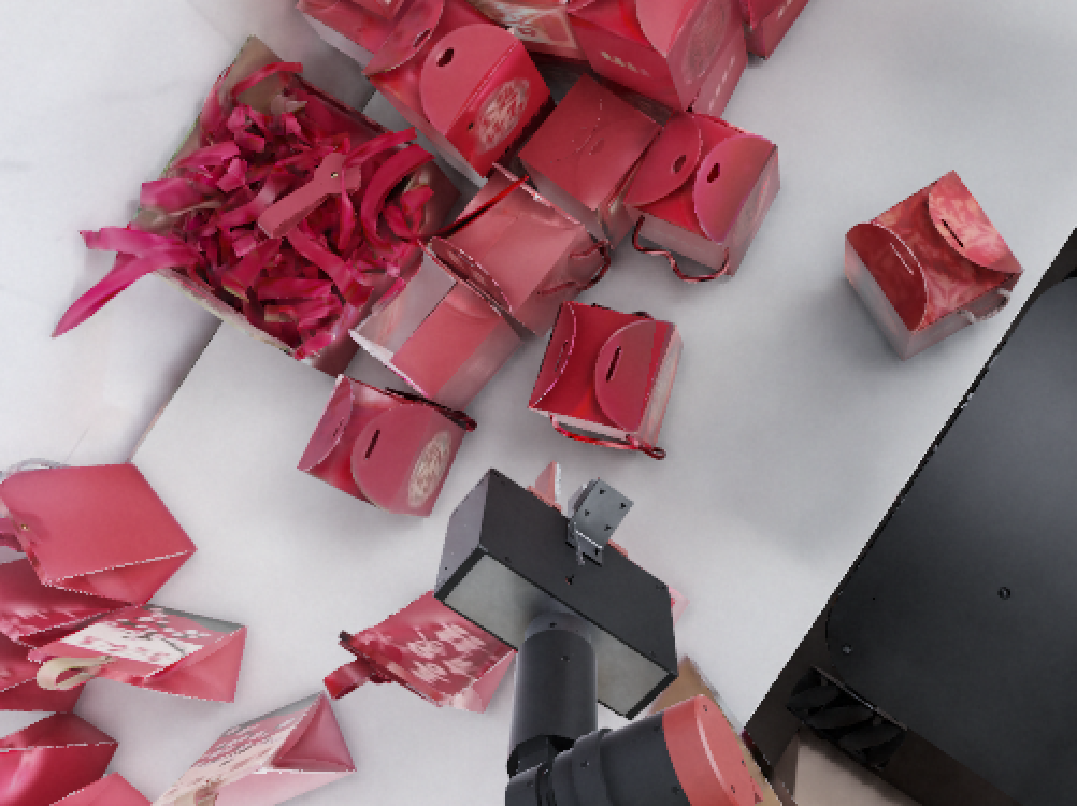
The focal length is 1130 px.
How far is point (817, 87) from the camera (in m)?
0.957
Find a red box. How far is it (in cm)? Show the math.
Position in the image: (375, 458)
Edges: (361, 500), (411, 393)
Size in the image = sqrt((411 - 361)^2 + (500 - 393)^2) = 118 px
Physical size ≈ 9.9 cm
Depth = focal length * physical size / size in the image = 1130 * 9.9 / 118 = 94.8 cm
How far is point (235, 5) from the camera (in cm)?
87.5
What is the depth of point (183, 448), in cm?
104.5
